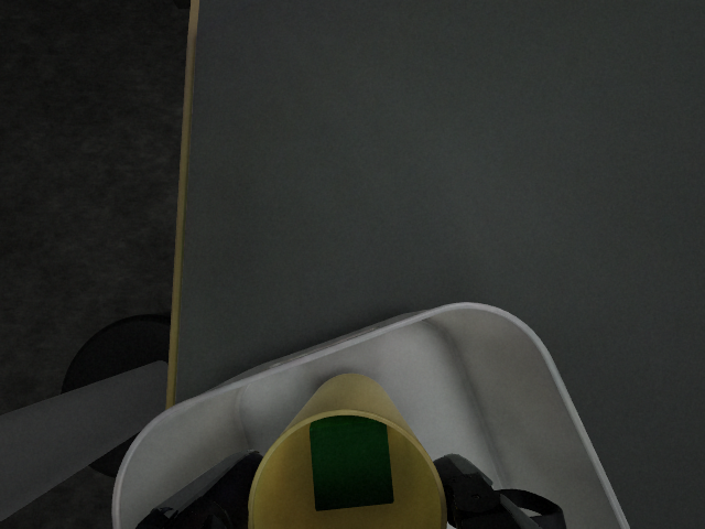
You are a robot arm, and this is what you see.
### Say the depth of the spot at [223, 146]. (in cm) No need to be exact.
Its depth is about 23 cm.

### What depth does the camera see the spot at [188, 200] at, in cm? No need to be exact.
Around 23 cm.

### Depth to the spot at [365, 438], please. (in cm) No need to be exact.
Maybe 13 cm.

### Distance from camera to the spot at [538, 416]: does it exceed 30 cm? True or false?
False

